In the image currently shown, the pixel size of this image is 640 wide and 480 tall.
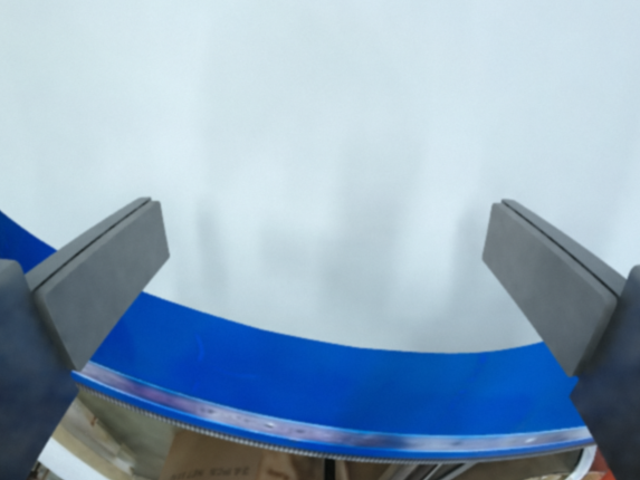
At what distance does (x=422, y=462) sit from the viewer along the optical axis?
38.4 cm

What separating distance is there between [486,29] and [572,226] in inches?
3.55

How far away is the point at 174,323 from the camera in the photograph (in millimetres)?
281

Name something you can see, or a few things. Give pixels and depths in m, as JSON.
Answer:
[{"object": "flat metal strip", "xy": [357, 442], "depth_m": 0.347}]

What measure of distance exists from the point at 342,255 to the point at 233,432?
1.071 feet

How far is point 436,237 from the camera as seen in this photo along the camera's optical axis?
0.124m

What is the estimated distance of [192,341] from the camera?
0.946ft

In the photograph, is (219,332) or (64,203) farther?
(219,332)

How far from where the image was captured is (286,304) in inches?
5.36

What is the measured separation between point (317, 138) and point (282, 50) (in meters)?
0.032

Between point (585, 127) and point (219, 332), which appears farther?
point (219, 332)

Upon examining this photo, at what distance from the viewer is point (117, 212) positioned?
0.247ft

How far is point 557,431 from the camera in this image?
0.365 meters

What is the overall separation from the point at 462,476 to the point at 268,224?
1.014m

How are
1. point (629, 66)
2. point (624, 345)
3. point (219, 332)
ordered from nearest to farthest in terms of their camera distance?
point (624, 345) → point (629, 66) → point (219, 332)

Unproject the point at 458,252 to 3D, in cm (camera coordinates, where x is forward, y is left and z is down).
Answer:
(12.7, -5.4, 0.5)

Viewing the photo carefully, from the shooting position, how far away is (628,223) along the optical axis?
0.120 meters

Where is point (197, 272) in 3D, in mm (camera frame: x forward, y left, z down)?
(131, 49, 13)
